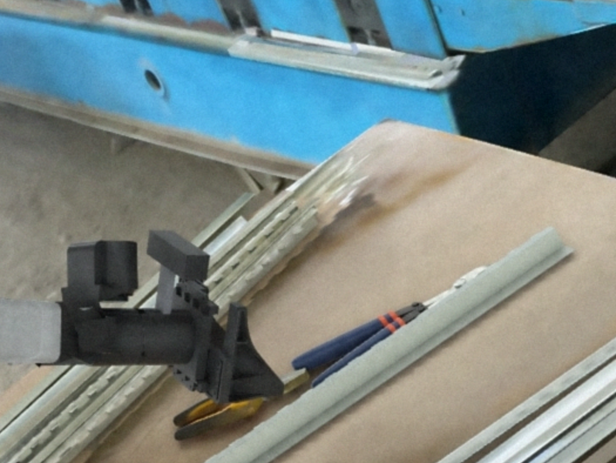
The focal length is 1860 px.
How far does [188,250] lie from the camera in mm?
1801

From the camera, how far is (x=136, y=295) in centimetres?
228.9

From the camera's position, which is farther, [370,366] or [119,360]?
[370,366]

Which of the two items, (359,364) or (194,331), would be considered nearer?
(194,331)

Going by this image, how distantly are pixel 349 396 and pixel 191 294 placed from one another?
217mm

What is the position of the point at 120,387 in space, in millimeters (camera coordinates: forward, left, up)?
(2102, 213, -176)

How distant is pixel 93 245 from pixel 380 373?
364mm

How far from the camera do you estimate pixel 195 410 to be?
2030 millimetres

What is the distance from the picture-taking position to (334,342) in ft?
6.627

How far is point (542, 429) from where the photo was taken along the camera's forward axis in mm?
1741

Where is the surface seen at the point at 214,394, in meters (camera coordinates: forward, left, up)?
(1.835, 0.093, -0.160)

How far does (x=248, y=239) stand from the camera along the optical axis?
2277 mm

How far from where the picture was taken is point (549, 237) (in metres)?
2.034

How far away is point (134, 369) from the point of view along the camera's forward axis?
212.4cm

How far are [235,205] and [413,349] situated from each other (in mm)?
482

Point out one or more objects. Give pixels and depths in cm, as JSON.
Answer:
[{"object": "long notched metal strip", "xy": [449, 316], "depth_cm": 199.7}]

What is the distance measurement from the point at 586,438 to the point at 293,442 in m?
0.344

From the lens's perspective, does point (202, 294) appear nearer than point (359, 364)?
Yes
